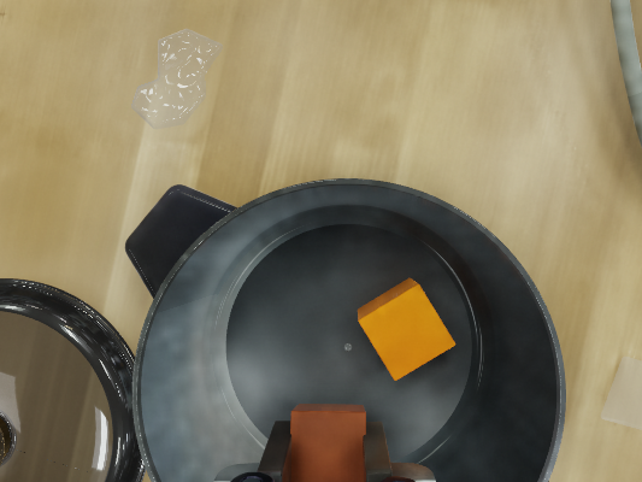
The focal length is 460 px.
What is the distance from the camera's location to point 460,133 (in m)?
0.19

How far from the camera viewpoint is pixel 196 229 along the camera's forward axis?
141 millimetres

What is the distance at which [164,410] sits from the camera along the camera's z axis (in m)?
0.15

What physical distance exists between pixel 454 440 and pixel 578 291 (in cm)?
7.9

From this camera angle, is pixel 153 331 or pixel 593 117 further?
pixel 593 117

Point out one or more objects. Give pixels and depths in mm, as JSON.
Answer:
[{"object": "orange block", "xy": [408, 310], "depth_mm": 163}]

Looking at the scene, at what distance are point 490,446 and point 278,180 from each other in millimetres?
129

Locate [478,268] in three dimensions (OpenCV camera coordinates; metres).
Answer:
(0.058, 0.010, 0.167)

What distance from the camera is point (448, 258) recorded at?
185 mm

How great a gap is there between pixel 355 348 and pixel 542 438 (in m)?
0.08

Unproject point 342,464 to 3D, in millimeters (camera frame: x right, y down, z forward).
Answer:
(7, 71, 147)

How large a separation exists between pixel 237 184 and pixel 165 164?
0.03m

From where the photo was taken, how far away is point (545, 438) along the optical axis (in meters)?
0.13

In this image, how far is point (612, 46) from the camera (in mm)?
185

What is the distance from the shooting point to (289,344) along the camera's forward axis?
0.628ft

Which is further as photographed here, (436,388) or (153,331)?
(436,388)

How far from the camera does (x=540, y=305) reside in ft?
0.42

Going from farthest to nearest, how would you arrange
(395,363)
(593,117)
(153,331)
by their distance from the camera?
1. (593,117)
2. (395,363)
3. (153,331)
